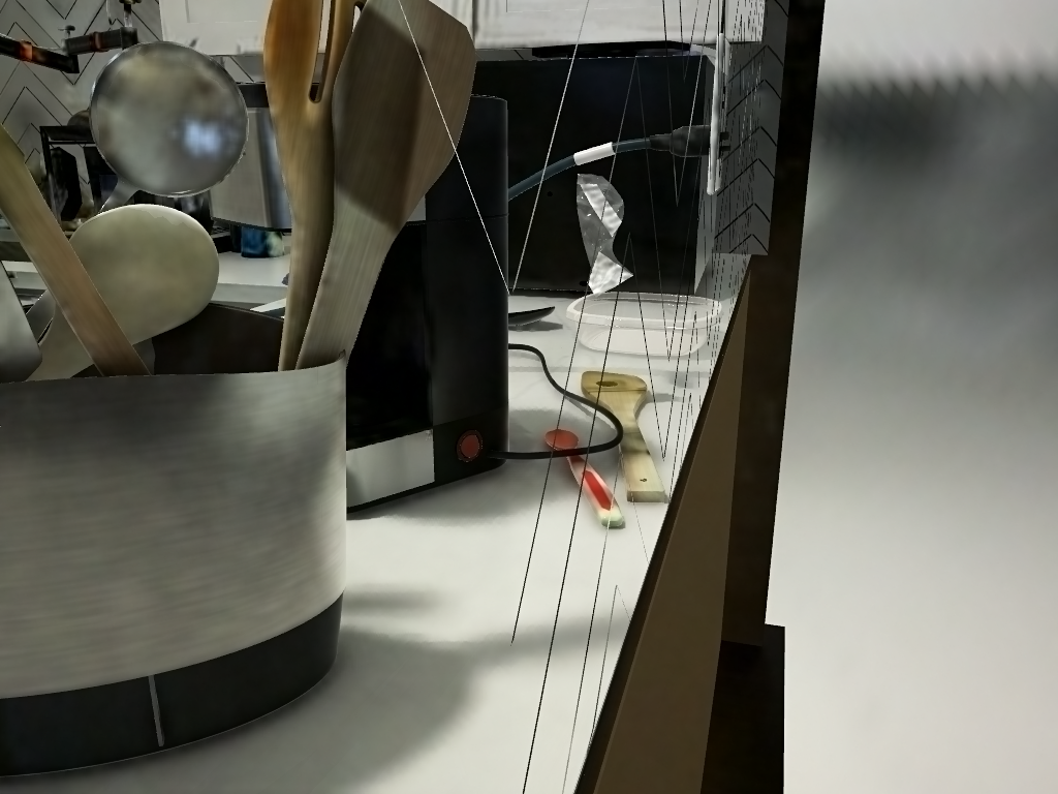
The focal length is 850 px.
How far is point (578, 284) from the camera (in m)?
1.243
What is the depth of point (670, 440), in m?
0.668
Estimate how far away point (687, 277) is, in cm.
120.0
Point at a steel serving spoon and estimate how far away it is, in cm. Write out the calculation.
Pixel: (174, 151)
Endpoints: (161, 40), (175, 197)
Size in the image = sqrt((175 - 161)^2 + (197 - 40)^2) = 158 px
True size ≈ 6.7 cm
Depth = focal length * true size / size in the image = 850 * 6.7 / 158 = 36.0 cm
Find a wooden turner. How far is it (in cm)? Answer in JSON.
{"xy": [370, 192], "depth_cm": 35.6}
